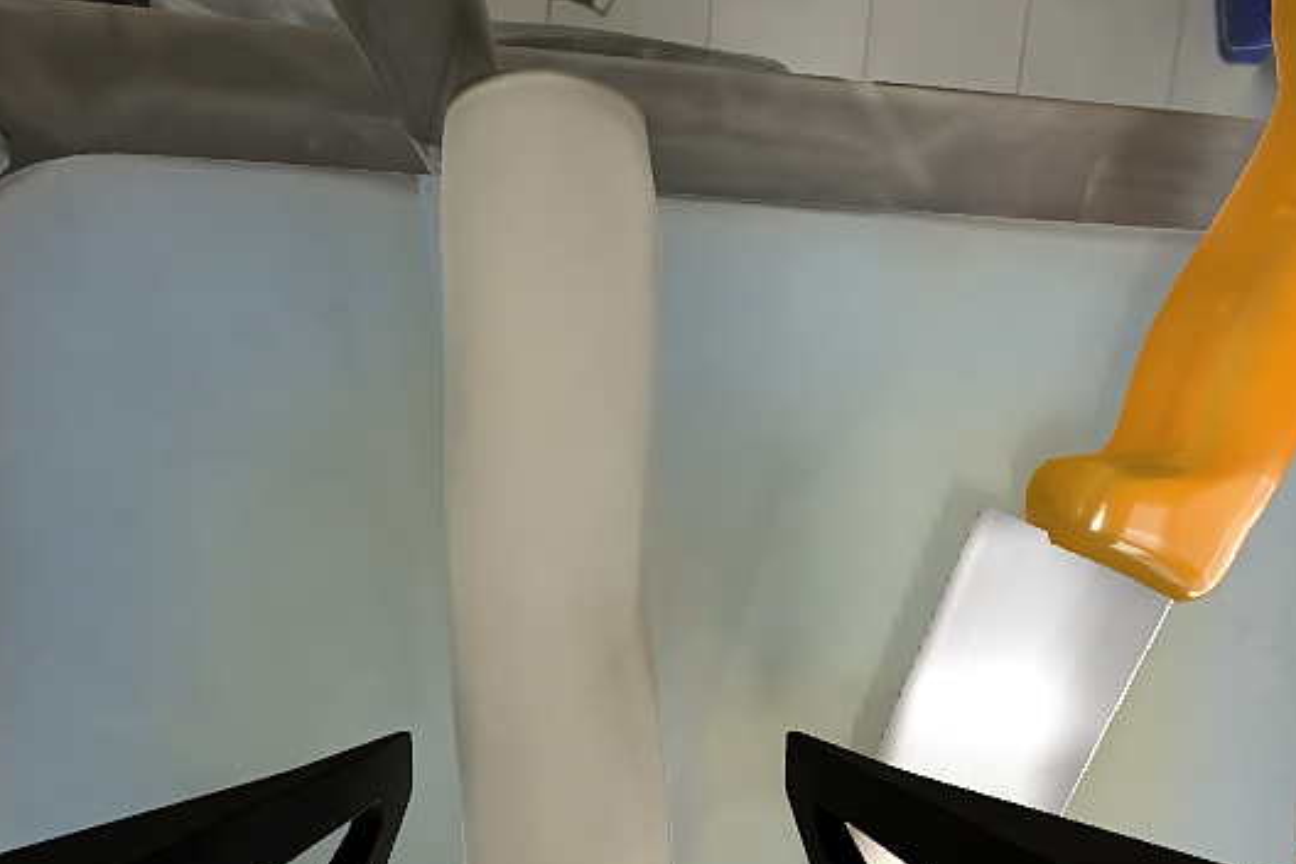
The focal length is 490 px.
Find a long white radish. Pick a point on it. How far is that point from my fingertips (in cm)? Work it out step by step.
Where the fingertips would meet: at (599, 760), depth ≈ 10.9 cm
Long white radish: at (578, 231), depth ≈ 7.3 cm
Forward = object depth - fingertip depth = 7.3 - 10.9 = -3.6 cm
Right of the fingertips ≈ -0.3 cm
Down from the fingertips ≈ -10.0 cm
Distance = √(forward² + right² + down²) = √((-3.6)² + (-0.3)² + (-10.0)²) = 10.6 cm
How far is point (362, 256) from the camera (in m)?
0.117
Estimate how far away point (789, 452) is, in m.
0.122
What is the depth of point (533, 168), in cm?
7.2
